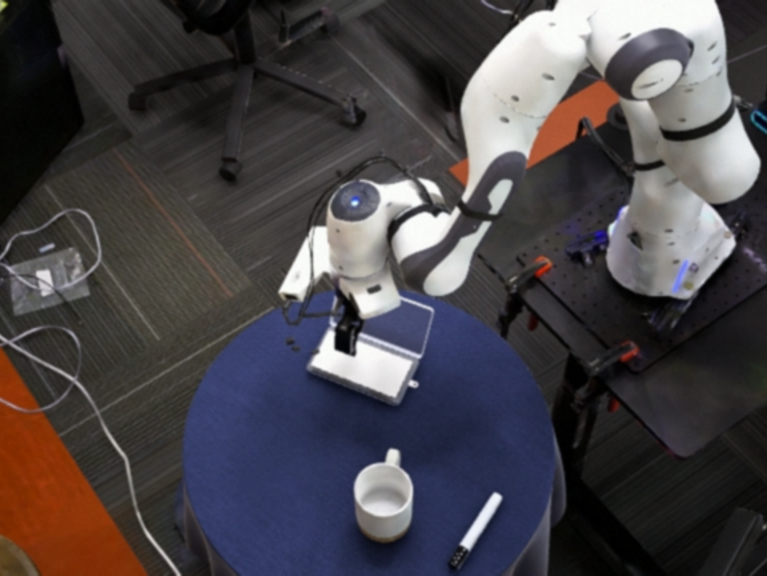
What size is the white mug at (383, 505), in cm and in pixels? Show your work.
Real size ≈ 12.7 cm
Endpoints: (383, 463), (383, 542)
Size in pixels = 542 - 463 = 79 px
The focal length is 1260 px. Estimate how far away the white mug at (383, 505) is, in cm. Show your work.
Distance from the camera = focal length * real size / size in pixels = 1260 * 12.7 / 79 = 202.6 cm
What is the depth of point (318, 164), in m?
3.350
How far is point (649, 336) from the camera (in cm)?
210.2
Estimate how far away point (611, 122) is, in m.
2.380
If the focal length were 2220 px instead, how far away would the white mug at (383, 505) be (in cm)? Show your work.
Distance from the camera = focal length * real size / size in pixels = 2220 * 12.7 / 79 = 356.9 cm
